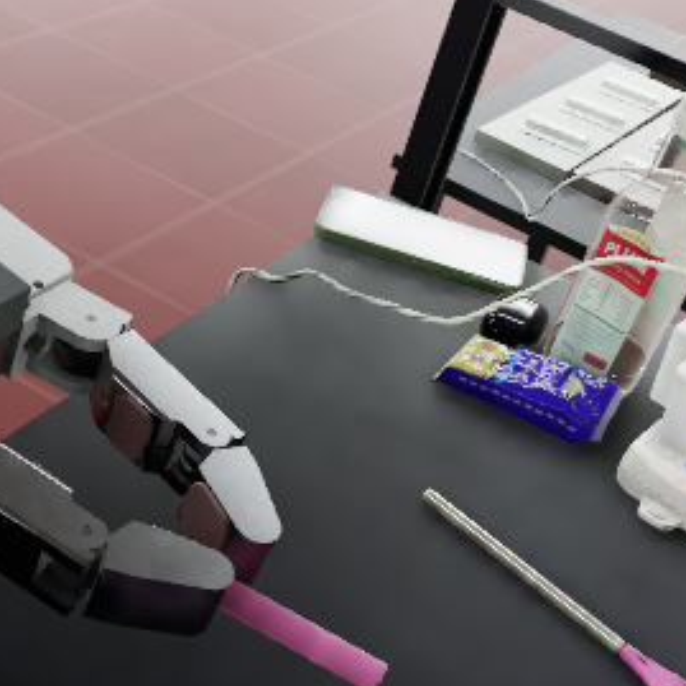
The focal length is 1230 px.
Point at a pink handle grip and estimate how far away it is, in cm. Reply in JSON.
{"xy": [240, 598], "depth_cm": 51.2}
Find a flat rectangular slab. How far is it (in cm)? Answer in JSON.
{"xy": [549, 146], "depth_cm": 111.7}
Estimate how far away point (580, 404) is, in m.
0.791
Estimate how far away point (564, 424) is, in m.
0.788
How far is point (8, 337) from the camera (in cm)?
55.8
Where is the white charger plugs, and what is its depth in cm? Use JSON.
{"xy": [682, 419], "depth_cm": 74.2}
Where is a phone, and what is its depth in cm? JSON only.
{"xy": [432, 248], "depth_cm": 93.1}
